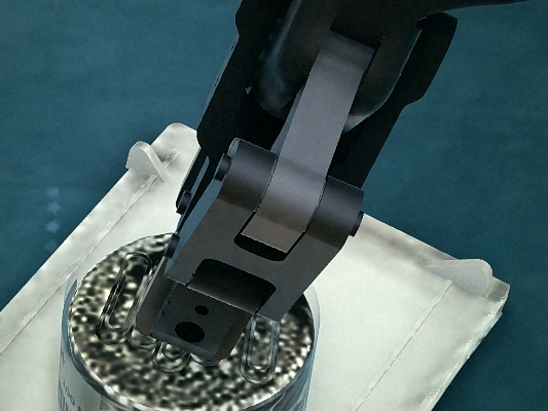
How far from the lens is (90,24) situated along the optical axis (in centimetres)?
65.9

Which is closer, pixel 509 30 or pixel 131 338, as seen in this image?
pixel 131 338

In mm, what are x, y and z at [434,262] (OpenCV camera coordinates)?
(40, 14, 600)

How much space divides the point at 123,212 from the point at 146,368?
80mm

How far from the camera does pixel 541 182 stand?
2.079 feet

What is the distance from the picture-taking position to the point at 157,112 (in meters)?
0.638

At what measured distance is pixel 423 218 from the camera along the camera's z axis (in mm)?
620

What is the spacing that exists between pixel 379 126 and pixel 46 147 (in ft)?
0.602

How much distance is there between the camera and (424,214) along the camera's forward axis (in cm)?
62.1

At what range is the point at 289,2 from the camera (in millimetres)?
446

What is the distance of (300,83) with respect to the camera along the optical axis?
42.9 centimetres

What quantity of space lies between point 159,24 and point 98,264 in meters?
0.129

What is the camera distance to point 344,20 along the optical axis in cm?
42.3

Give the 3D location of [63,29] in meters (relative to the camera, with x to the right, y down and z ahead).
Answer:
(-0.058, -0.048, 0.656)

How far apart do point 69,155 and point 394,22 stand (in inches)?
8.53

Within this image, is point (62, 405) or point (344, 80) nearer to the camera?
point (344, 80)

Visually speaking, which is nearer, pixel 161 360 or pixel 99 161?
pixel 161 360
